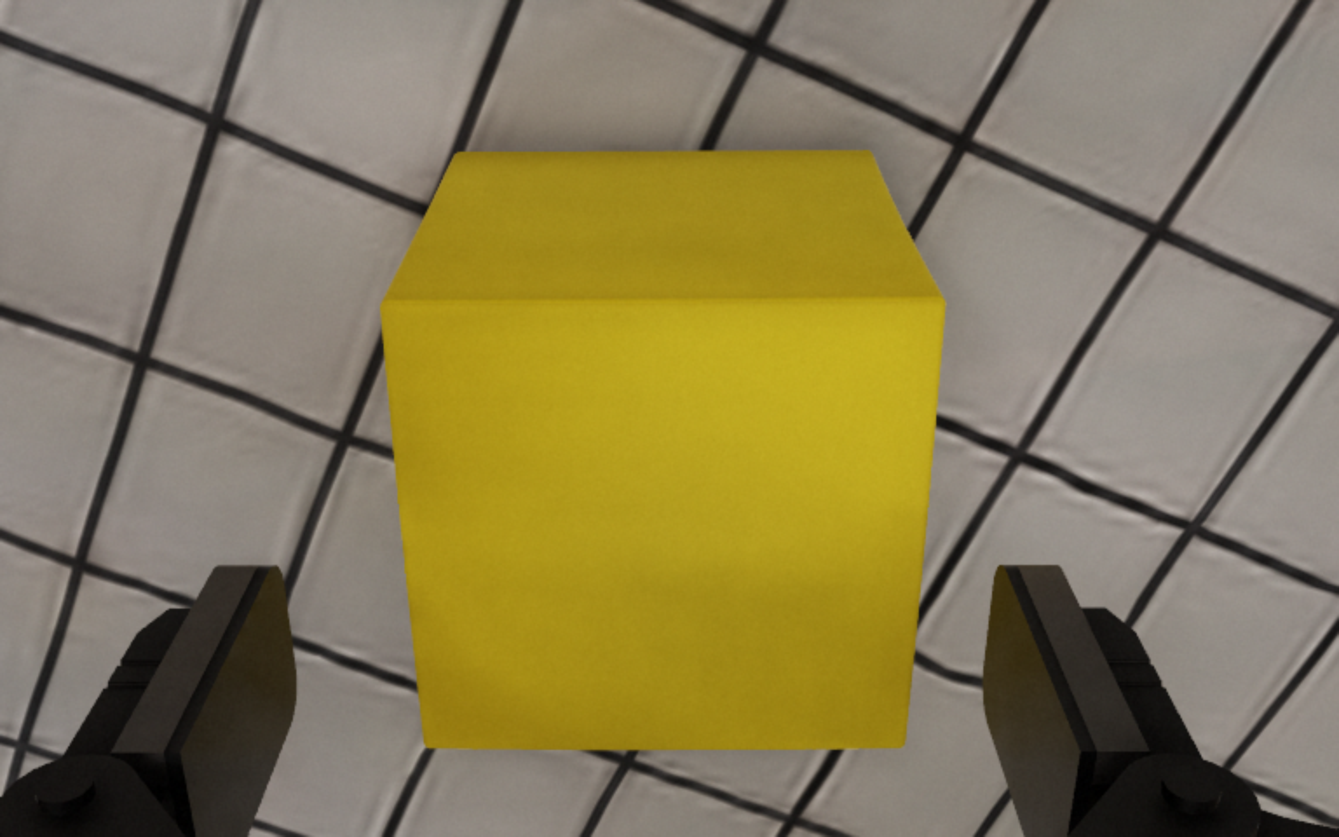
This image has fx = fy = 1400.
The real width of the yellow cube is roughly 7 centimetres.
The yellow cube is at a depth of 17 centimetres.
